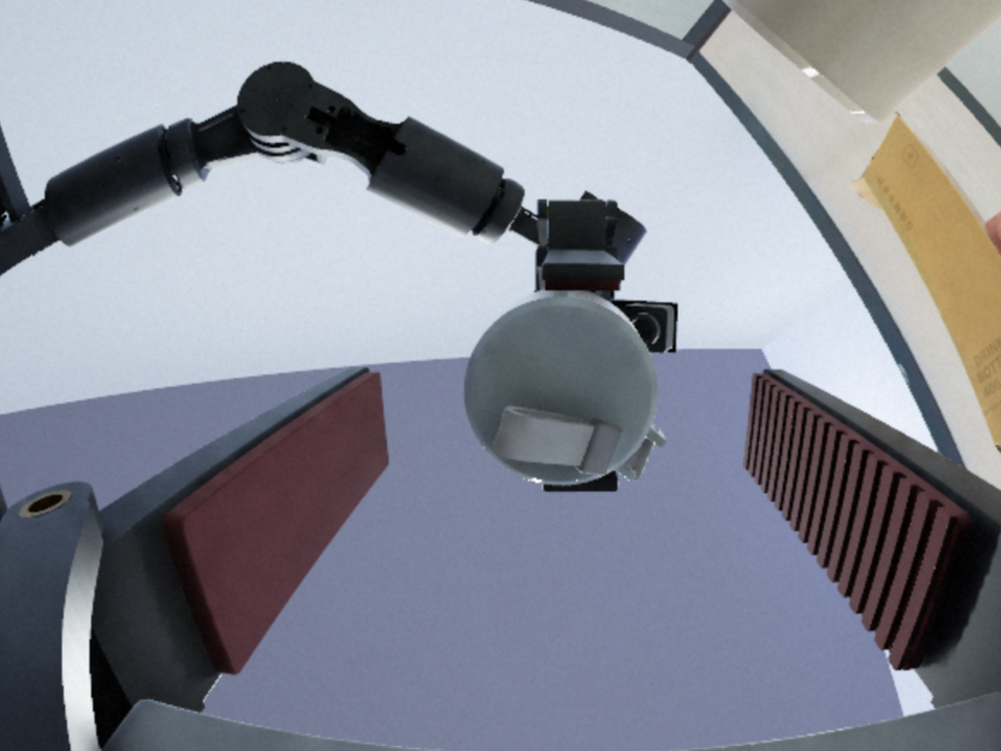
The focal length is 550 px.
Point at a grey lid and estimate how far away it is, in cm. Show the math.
Position in the image: (528, 384)
Edge pixels: (556, 290), (568, 484)
Size in the image = sqrt((568 - 556)**2 + (484 - 290)**2) = 194 px
Real size ~ 5.2 cm
Depth = focal length * real size / size in the image = 550 * 5.2 / 194 = 14.7 cm
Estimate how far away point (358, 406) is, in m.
0.097
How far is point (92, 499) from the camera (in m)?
0.037
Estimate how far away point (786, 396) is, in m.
0.094
